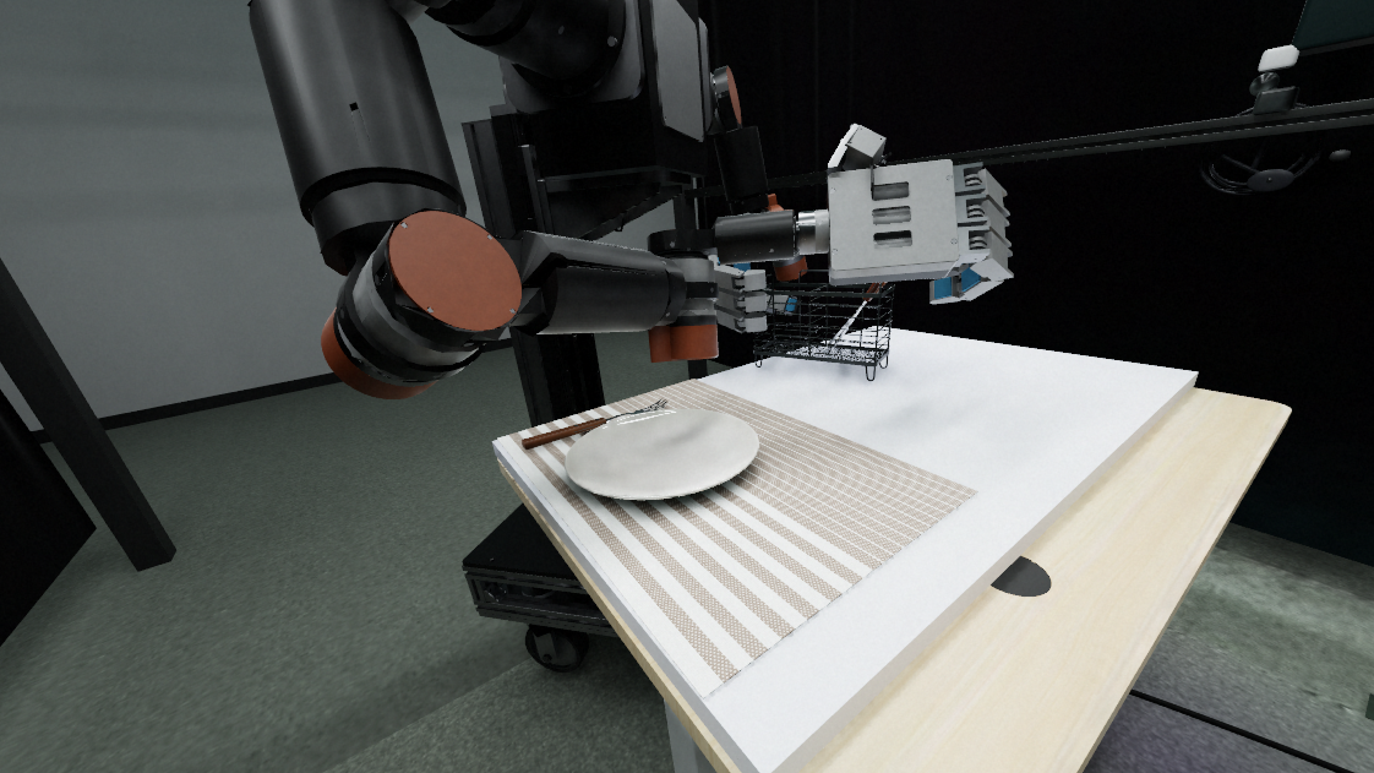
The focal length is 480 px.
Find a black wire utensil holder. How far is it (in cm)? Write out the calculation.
Position in the image: (866, 352)
Endpoints: (769, 315), (890, 330)
Size in the image = √((890 − 769)² + (330 − 315)²) = 122 px
Physical size ≈ 20.3 cm
Distance from the camera = focal length × physical size / size in the image = 480 × 20.3 / 122 = 79.9 cm
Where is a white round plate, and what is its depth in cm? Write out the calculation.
Position in the image: (623, 471)
Endpoints: (564, 466), (759, 442)
Size in the image = √((759 − 564)² + (466 − 442)²) = 196 px
Physical size ≈ 19.9 cm
Distance from the camera = focal length × physical size / size in the image = 480 × 19.9 / 196 = 48.7 cm
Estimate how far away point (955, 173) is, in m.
0.448
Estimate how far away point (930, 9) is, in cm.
140.6
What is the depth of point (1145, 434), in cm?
54.4
